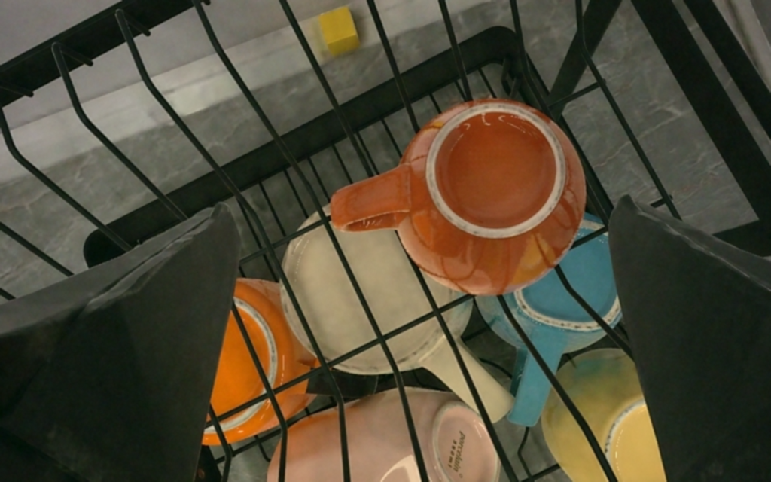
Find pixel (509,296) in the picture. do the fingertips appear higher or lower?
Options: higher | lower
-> higher
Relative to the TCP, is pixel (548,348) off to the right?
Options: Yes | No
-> Yes
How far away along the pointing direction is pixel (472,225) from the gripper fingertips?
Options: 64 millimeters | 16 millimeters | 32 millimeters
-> 16 millimeters
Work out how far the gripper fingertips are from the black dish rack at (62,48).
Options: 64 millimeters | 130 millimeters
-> 130 millimeters
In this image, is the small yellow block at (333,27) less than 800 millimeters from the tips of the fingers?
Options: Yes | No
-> Yes
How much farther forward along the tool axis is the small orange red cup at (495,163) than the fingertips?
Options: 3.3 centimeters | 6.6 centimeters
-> 3.3 centimeters
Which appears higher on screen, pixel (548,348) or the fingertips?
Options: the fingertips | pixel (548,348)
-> the fingertips
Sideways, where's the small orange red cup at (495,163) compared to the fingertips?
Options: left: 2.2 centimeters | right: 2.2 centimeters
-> right: 2.2 centimeters
